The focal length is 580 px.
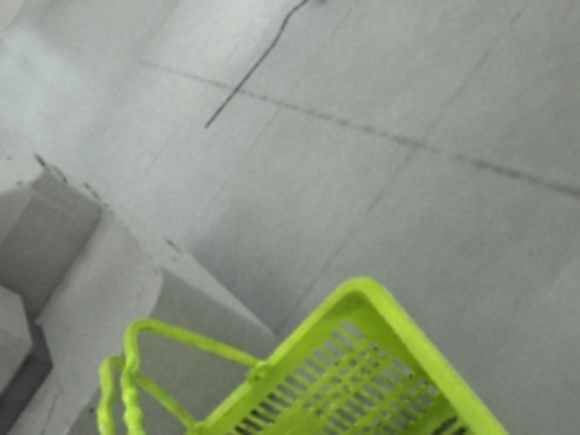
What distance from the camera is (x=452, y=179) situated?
2.444 feet

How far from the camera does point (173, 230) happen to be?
118.6cm

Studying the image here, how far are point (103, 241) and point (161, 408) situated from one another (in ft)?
0.84

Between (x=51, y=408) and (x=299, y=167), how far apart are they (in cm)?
55.6

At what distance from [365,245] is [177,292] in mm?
284

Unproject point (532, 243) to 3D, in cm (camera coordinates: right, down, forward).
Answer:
(24.2, 2.9, 62.5)

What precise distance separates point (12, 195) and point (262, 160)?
478mm

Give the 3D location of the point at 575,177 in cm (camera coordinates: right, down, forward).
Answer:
(28.6, -3.9, 63.6)

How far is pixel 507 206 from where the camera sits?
0.67m

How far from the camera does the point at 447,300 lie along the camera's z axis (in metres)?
0.65

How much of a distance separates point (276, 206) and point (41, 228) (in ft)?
1.26

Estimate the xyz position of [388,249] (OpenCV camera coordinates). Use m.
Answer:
(0.121, 0.042, 0.752)

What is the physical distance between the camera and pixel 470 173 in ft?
2.40

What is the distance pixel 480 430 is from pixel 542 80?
1.667ft

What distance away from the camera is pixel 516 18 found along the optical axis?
0.83 meters

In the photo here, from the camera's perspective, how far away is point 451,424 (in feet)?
1.88

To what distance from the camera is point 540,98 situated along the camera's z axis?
2.377 feet

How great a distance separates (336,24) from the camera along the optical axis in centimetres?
116.8
